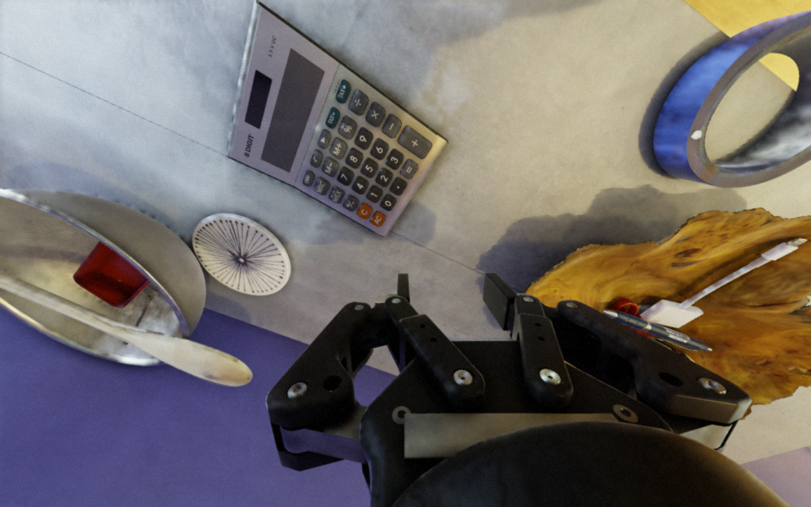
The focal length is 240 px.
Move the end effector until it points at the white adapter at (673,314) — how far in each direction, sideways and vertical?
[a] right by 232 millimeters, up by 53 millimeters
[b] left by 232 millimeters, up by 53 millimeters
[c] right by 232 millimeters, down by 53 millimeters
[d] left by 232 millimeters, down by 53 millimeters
[c]
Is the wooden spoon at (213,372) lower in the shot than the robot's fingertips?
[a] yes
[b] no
[a]
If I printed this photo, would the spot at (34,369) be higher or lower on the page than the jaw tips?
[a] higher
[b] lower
[b]
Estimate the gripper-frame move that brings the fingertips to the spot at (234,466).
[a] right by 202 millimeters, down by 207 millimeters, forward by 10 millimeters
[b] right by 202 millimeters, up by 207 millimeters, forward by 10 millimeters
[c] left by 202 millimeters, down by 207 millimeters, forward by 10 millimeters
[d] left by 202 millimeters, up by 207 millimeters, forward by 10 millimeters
[c]
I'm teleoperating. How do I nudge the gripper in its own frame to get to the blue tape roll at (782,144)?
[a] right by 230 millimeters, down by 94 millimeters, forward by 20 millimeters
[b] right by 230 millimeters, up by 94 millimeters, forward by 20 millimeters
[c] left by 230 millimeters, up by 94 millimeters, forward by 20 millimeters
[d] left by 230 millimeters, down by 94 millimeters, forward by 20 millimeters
[b]
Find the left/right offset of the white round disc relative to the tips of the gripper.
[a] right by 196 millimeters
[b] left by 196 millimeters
[b]
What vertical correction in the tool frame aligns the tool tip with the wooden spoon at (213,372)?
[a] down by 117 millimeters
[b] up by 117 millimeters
[a]
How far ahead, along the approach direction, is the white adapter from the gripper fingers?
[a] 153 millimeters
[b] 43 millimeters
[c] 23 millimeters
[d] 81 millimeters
[b]
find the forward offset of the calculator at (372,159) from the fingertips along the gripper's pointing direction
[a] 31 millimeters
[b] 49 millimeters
[b]
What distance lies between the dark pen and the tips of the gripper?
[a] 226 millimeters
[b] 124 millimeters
[a]
